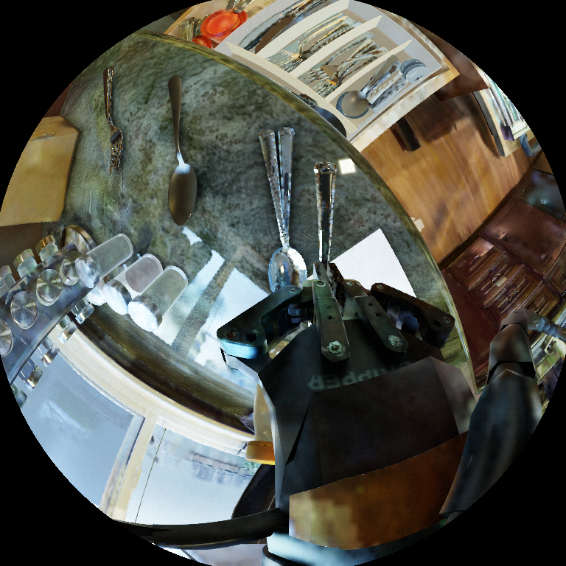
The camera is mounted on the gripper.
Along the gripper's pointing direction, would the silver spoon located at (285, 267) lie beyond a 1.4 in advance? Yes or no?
yes
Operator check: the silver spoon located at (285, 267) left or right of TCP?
left
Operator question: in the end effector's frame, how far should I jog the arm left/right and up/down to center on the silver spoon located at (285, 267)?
1.3 in to the left, 0.9 in down
